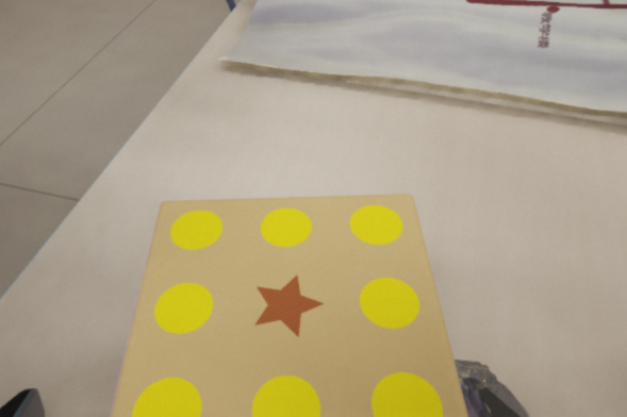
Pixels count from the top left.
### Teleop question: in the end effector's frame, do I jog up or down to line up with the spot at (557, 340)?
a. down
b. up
a

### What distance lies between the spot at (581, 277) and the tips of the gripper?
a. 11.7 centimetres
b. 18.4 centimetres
a

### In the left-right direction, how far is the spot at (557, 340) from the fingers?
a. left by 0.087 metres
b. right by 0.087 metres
b

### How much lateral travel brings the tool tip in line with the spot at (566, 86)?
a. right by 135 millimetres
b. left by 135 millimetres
a

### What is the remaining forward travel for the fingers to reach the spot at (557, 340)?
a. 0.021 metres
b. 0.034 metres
b

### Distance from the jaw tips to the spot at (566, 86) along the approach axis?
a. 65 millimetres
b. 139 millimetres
b

